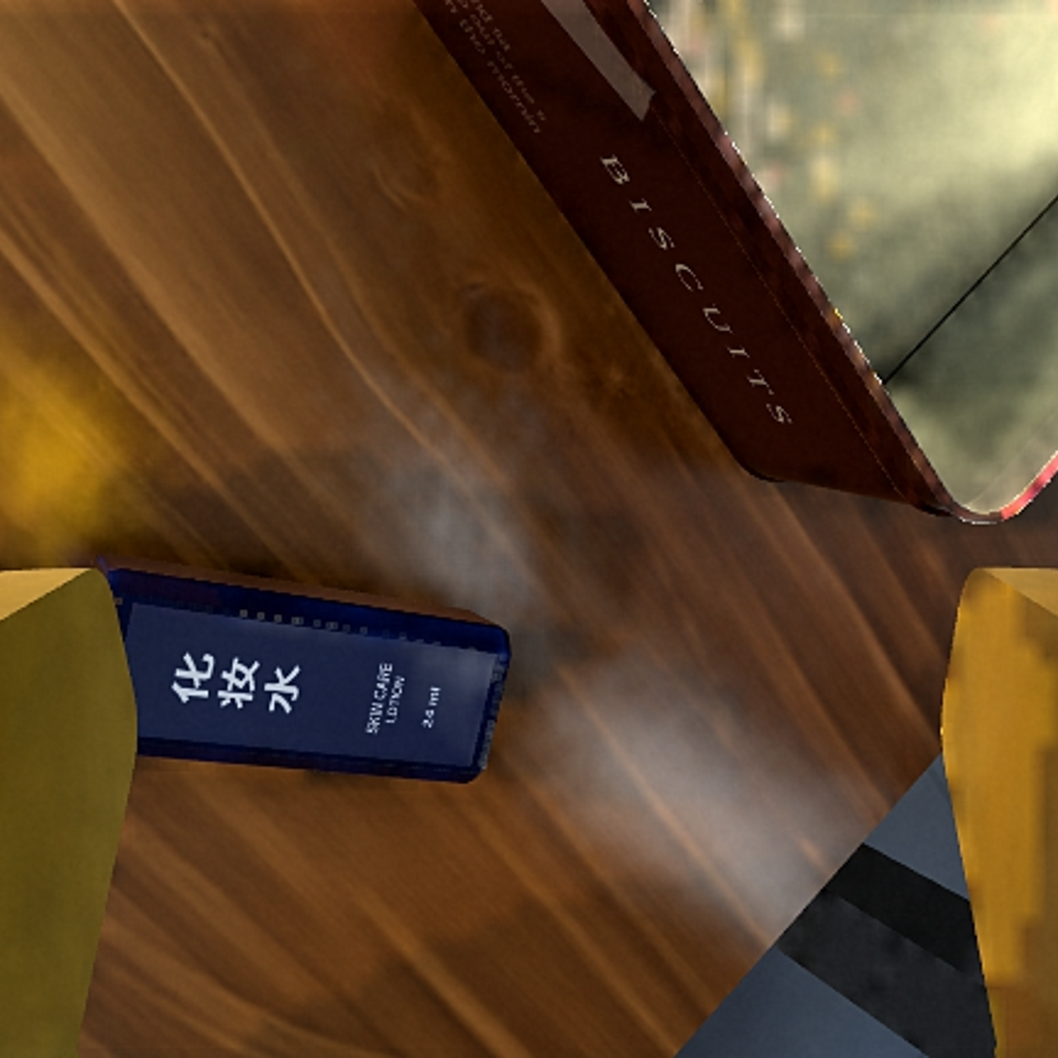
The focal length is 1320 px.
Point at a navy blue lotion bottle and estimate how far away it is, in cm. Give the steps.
Location: (375, 686)
Endpoints: (276, 768), (305, 583)
Apparent size = sqrt((305 - 276)^2 + (768 - 583)^2) = 187 px
Actual size: about 3.0 cm
Depth = focal length * actual size / apparent size = 1320 * 3.0 / 187 = 21.2 cm
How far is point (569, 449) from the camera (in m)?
0.25
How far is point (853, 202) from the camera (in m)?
0.27
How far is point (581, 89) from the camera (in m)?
0.20
